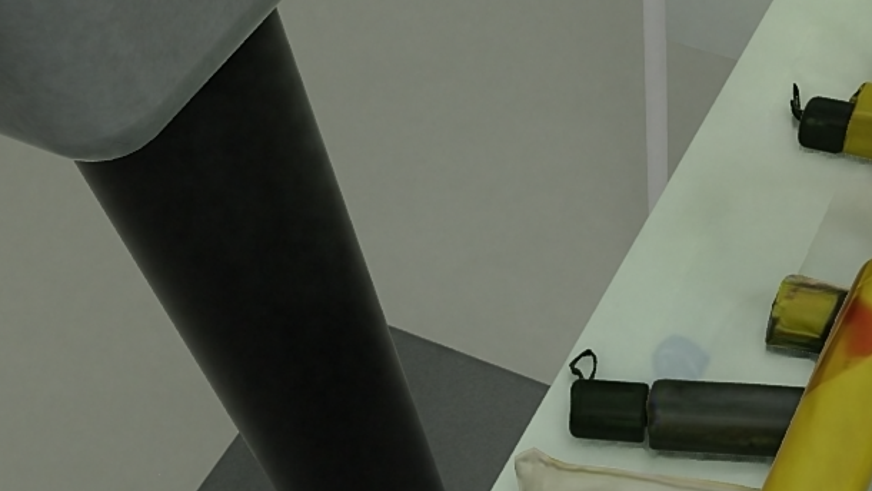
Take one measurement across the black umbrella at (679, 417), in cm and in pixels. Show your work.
Real span ≈ 4.3 cm
Opposite edges: (674, 452), (686, 379)
Span in the image = √((686 - 674)² + (452 - 379)²) = 74 px
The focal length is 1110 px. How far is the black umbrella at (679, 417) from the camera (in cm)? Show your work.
Distance = focal length × real span / span in the image = 1110 × 4.3 / 74 = 64.5 cm
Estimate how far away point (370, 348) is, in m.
0.75
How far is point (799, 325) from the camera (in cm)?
67.6
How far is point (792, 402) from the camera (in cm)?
63.9
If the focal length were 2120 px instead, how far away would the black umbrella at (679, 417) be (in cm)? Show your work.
Distance = focal length × real span / span in the image = 2120 × 4.3 / 74 = 123.2 cm
